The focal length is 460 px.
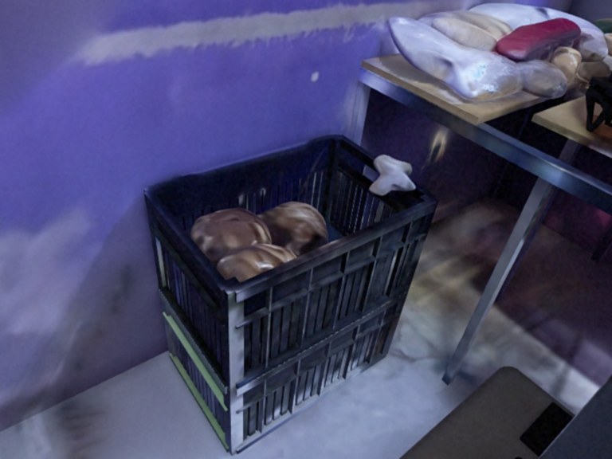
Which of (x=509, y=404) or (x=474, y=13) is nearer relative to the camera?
(x=509, y=404)

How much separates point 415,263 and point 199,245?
1.767ft

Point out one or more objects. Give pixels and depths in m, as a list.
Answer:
- pale loaf [449,30]: 1.058 m
- crumpled plastic bag [549,75]: 1.035 m
- black plastic crate [318,290]: 0.957 m
- white plastic bag [457,60]: 1.011 m

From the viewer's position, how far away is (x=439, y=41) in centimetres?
104.1

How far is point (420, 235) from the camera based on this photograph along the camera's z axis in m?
1.083

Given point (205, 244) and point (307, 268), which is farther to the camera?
point (205, 244)

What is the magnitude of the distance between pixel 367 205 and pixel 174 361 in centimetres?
68.7

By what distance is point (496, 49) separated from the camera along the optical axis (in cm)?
108.4

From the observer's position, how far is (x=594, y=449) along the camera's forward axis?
64.1 centimetres

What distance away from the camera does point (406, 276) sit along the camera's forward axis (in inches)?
46.23

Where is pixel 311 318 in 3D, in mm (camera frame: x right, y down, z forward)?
(13, 193, 1007)

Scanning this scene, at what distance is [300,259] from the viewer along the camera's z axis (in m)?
0.849

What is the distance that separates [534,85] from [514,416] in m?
0.754

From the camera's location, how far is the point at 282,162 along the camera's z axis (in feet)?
3.825

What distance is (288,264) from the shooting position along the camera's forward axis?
835mm

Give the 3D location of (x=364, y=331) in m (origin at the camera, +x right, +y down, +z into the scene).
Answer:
(0.154, 0.267, 1.217)

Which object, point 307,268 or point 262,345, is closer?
point 307,268

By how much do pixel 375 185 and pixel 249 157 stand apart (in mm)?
308
